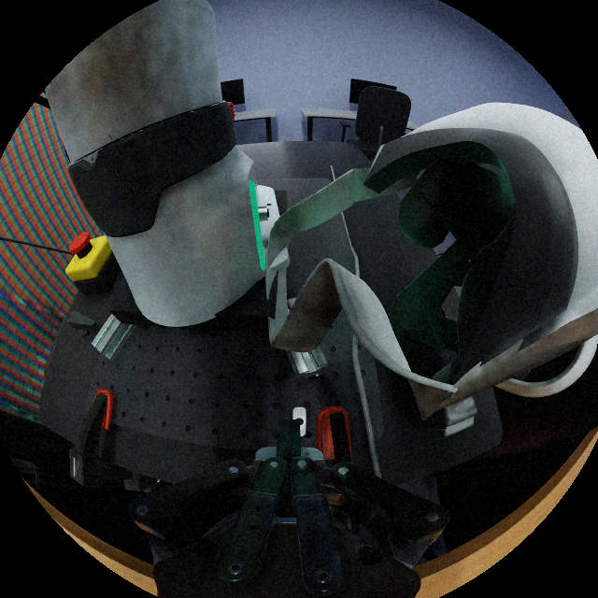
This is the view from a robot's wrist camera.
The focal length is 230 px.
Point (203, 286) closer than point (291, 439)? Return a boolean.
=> False
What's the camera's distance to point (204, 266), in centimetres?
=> Roughly 14.4 centimetres.
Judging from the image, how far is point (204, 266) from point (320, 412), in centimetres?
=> Roughly 13.8 centimetres.
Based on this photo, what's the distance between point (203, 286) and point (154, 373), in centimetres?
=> Roughly 11.7 centimetres.
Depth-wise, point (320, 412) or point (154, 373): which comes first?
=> Point (320, 412).
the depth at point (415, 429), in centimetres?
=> Roughly 16.8 centimetres.
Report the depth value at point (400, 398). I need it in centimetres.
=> Roughly 18.3 centimetres.
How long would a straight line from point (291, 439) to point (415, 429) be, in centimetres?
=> Roughly 13.4 centimetres.
